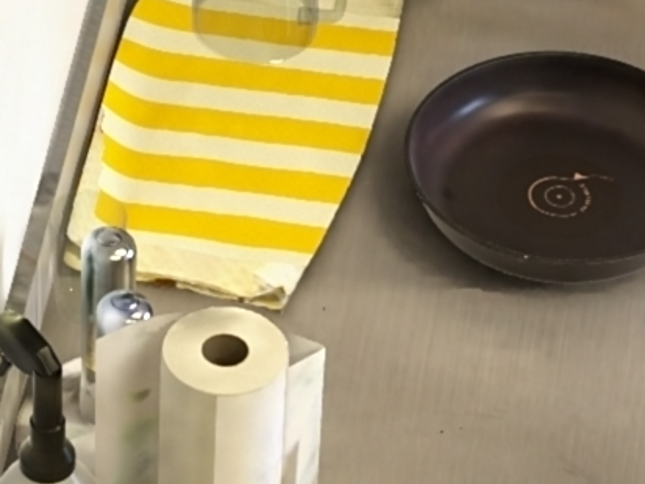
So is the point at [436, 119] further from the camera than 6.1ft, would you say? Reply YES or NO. YES
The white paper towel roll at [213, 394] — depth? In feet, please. 12.5
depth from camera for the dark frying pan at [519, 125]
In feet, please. 14.7
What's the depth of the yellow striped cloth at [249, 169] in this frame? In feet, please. 14.5
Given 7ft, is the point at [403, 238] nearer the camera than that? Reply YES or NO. NO
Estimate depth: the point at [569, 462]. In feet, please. 13.6
